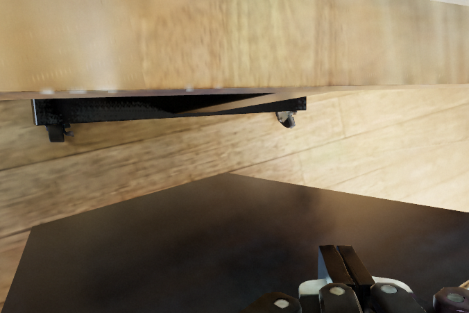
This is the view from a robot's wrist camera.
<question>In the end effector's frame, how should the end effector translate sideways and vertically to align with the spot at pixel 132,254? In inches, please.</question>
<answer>7.2 inches left and 4.3 inches down</answer>
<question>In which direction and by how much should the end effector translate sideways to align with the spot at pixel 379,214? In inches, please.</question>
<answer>4.0 inches right</answer>
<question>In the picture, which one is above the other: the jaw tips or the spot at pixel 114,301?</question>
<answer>the jaw tips</answer>
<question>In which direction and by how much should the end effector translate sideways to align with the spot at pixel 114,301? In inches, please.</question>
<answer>6.3 inches left</answer>
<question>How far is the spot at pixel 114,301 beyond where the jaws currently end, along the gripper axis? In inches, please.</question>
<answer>5.8 inches</answer>
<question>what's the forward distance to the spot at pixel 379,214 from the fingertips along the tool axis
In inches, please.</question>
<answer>9.4 inches</answer>
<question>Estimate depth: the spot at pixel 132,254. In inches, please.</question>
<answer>17.4 inches</answer>
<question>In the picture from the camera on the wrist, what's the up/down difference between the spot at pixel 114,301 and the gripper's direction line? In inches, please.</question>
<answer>4.0 inches down</answer>
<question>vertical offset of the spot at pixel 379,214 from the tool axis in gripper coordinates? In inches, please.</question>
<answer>2.1 inches down</answer>
